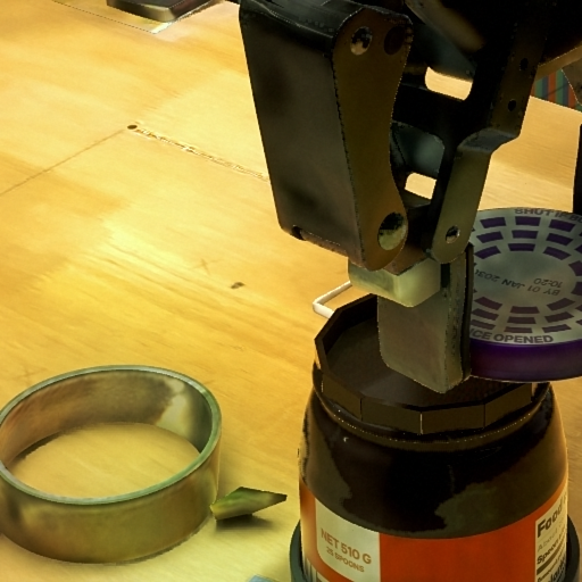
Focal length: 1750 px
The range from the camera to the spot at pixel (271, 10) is 33.7 cm.
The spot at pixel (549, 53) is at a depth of 37.3 cm.
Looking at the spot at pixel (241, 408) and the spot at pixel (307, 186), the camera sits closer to the spot at pixel (307, 186).
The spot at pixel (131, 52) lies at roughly 94.1 cm from the camera.
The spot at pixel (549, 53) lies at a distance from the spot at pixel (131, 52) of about 59.0 cm.
